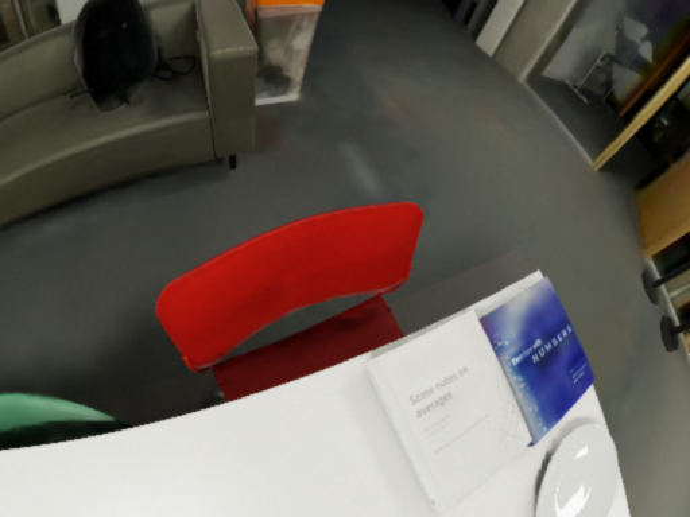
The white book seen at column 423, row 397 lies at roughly 38 cm from the camera.
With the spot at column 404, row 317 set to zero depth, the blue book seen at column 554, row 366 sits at -84 cm.
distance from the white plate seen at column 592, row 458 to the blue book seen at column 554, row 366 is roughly 25 cm
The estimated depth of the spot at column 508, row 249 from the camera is 160 cm.
